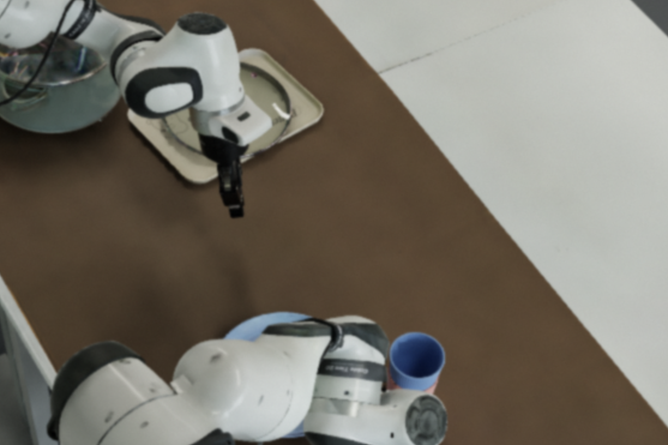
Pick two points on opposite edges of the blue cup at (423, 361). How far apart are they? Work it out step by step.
Actual size ≈ 8.7 cm
Edge pixels: (389, 361), (444, 361)
Size in pixels = 444 - 389 = 55 px
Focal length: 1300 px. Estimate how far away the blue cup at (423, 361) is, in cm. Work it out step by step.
Depth = focal length × actual size / size in pixels = 1300 × 8.7 / 55 = 205.6 cm
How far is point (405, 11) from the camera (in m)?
2.629
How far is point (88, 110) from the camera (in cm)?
224.7
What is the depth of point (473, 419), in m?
2.059
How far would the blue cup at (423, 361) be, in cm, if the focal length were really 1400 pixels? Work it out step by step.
Depth = focal length × actual size / size in pixels = 1400 × 8.7 / 55 = 221.5 cm
